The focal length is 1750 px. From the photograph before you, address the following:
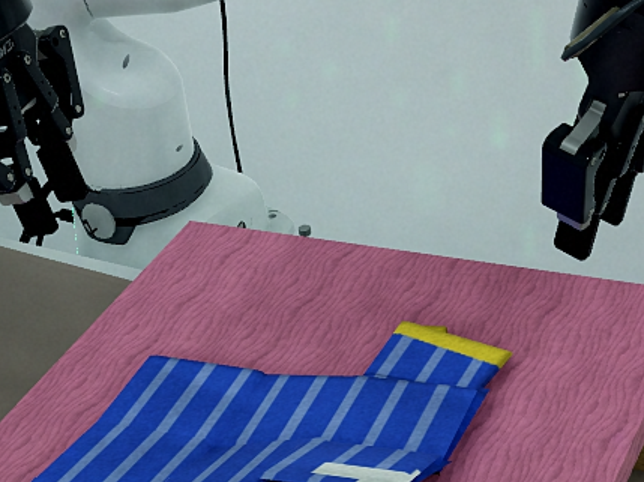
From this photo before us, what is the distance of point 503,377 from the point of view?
108.1 cm

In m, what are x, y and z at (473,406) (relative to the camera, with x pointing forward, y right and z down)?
(1.043, 0.091, 0.099)

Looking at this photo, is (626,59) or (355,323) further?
(355,323)

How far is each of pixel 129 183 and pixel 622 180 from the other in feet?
1.959

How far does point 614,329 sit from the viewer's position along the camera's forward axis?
1112 mm

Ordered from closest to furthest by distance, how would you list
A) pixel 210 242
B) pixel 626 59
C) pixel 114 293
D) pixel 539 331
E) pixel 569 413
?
pixel 626 59 < pixel 569 413 < pixel 539 331 < pixel 210 242 < pixel 114 293

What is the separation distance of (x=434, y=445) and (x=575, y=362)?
131 mm

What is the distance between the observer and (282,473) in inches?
37.39

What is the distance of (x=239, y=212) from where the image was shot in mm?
1601

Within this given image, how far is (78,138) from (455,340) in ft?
1.633

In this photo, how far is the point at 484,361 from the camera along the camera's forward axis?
42.64 inches

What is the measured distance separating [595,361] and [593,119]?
22.3 cm

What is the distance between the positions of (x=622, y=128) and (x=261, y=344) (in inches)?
12.56

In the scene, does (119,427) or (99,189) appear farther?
(99,189)

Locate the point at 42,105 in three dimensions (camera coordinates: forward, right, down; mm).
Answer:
(1071, -170, -82)

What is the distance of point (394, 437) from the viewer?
3.330ft

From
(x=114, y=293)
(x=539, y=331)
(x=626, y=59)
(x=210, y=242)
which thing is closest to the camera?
(x=626, y=59)

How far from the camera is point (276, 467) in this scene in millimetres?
961

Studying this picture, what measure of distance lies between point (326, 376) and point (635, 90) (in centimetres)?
29.3

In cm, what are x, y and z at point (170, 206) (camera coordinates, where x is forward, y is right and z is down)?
(151.1, -13.1, -3.0)

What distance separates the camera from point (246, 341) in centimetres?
114.7

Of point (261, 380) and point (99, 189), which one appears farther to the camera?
point (99, 189)

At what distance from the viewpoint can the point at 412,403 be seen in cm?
104.4
